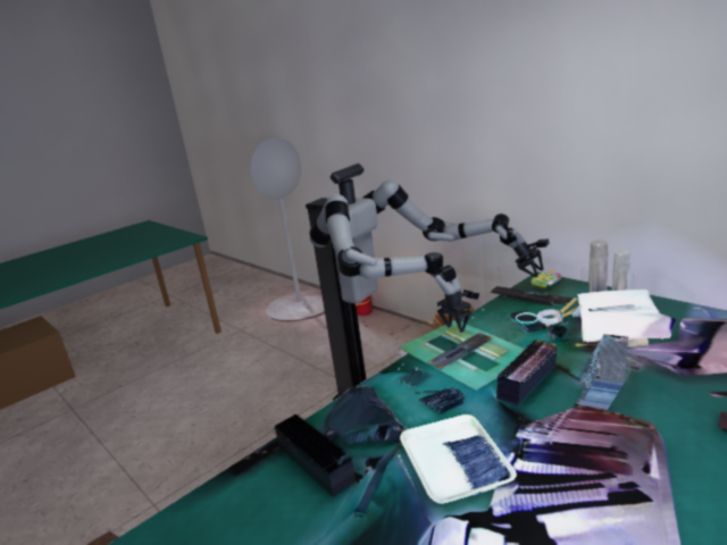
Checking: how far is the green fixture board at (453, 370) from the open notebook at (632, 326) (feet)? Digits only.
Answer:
2
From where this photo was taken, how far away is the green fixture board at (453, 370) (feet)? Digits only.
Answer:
6
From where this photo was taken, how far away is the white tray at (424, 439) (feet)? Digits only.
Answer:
5
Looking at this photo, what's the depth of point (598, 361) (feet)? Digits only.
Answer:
5
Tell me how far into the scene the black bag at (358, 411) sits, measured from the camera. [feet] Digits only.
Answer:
5
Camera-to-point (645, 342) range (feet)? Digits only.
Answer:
6
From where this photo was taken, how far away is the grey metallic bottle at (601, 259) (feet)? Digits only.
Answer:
7
